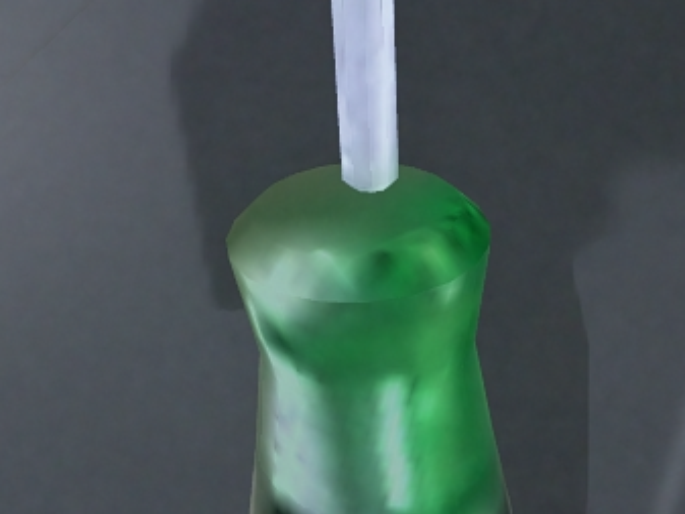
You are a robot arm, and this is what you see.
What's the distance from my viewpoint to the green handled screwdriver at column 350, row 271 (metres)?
0.09
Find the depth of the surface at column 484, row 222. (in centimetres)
10
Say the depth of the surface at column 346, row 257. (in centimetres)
9
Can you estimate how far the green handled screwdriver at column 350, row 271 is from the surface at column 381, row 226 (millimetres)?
7
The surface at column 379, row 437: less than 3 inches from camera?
No
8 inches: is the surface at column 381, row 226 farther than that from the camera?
No
